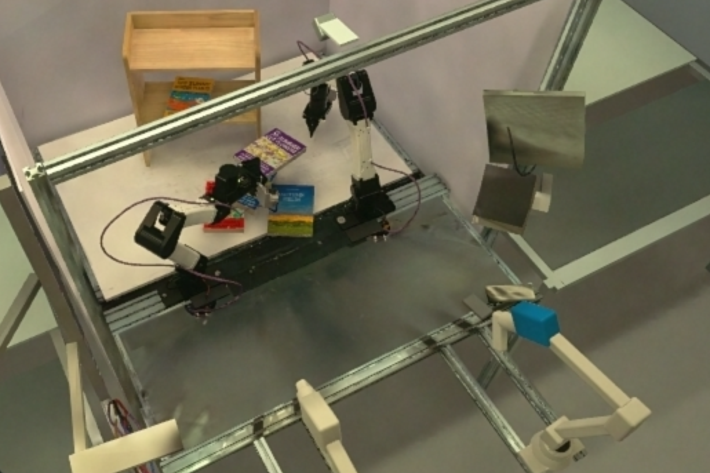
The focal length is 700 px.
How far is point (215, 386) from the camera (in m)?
1.953
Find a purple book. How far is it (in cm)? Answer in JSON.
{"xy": [279, 145], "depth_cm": 218.5}
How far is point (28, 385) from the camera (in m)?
1.966
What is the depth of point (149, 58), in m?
2.084
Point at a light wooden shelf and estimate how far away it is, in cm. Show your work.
Location: (157, 43)
Edge pixels: (125, 69), (260, 66)
Size in the image = √((260 - 125)² + (69 - 66)²) = 135 px
Physical size ≈ 39.7 cm
Distance = focal length × physical size / size in the image = 700 × 39.7 / 135 = 205.9 cm
